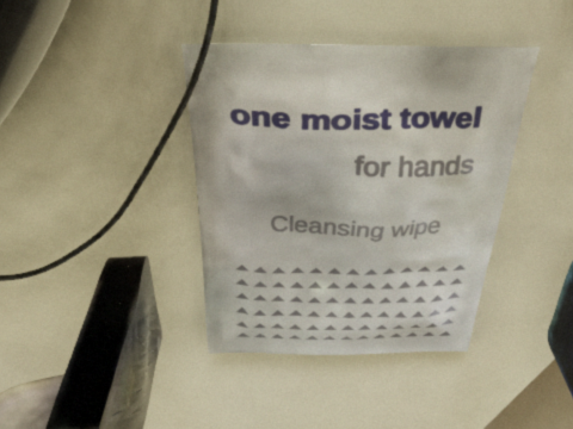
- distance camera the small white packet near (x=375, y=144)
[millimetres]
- 126 mm
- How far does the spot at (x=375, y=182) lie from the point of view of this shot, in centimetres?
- 13.0 cm
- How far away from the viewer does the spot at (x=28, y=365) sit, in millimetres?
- 170 mm
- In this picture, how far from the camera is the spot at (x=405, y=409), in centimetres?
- 17.9 cm
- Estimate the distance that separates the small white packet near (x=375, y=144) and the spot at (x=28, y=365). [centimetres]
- 11.1 cm
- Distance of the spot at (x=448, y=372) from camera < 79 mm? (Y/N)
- N
